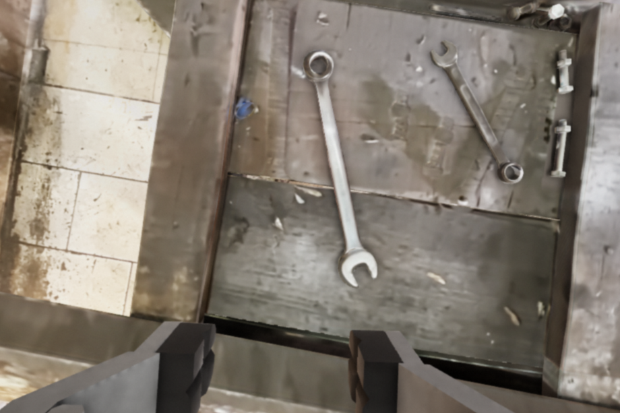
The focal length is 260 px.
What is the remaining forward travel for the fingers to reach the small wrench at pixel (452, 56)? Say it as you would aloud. Seven inches
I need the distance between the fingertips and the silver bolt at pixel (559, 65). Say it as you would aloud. Fifteen inches
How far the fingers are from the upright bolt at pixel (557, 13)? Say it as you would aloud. Sixteen inches
